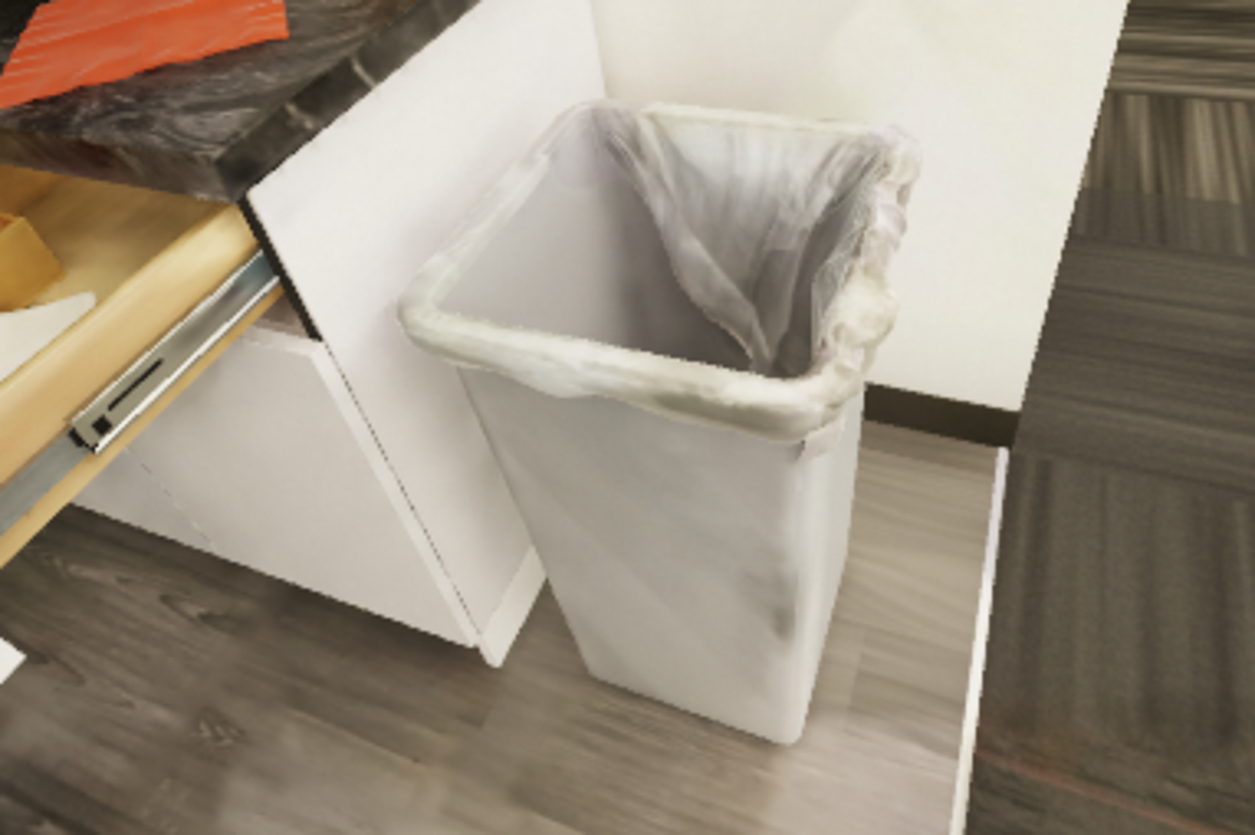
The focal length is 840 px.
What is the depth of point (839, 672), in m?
1.128
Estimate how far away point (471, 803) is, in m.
1.058
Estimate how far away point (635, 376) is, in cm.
60.7
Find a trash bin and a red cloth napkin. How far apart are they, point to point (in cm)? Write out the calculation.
Trash bin: at (750, 251), depth ≈ 89.6 cm
Red cloth napkin: at (54, 67), depth ≈ 73.5 cm
Difference across the image ≈ 64.5 cm
Depth difference = 89.6 − 73.5 = 16.1 cm
Straight-line distance = √(difference across the image² + depth difference²) = √(64.5² + 16.1²) = 66.5 cm
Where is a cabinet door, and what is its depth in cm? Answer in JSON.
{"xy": [248, 422], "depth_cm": 88.7}
